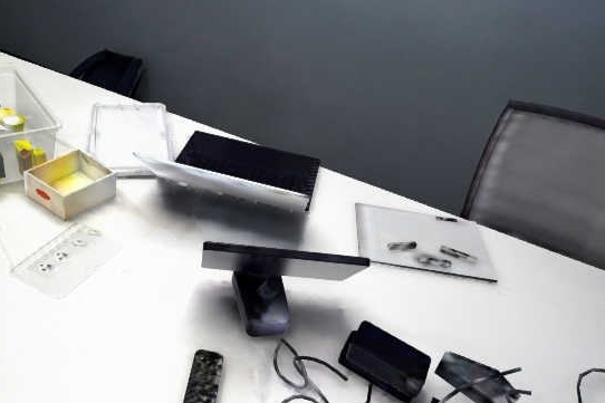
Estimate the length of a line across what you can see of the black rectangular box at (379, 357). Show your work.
True size ≈ 14.7 cm
Endpoints: (347, 340), (424, 383)
Size in the image = sqrt((424 - 347)^2 + (383 - 340)^2) = 88 px
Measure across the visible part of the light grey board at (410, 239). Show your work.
True size ≈ 29.2 cm
Endpoints: (357, 230), (487, 252)
Size in the image = sqrt((487 - 357)^2 + (252 - 230)^2) = 132 px
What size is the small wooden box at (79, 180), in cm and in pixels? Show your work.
True size ≈ 16.0 cm
Endpoints: (34, 201), (109, 167)
Size in the image = sqrt((109 - 34)^2 + (201 - 167)^2) = 82 px
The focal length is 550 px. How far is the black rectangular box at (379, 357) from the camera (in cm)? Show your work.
Depth = focal length * true size / size in the image = 550 * 14.7 / 88 = 91.9 cm
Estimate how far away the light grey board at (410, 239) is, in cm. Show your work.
Depth = focal length * true size / size in the image = 550 * 29.2 / 132 = 121.7 cm
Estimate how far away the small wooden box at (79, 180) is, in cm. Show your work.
Depth = focal length * true size / size in the image = 550 * 16.0 / 82 = 107.3 cm
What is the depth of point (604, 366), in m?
0.995
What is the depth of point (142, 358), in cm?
85.2
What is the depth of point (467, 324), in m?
1.027
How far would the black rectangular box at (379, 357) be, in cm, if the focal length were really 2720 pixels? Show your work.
Depth = focal length * true size / size in the image = 2720 * 14.7 / 88 = 454.4 cm
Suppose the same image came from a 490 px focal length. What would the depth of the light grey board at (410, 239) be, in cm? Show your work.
Depth = focal length * true size / size in the image = 490 * 29.2 / 132 = 108.4 cm
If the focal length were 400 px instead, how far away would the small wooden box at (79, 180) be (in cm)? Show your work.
Depth = focal length * true size / size in the image = 400 * 16.0 / 82 = 78.0 cm
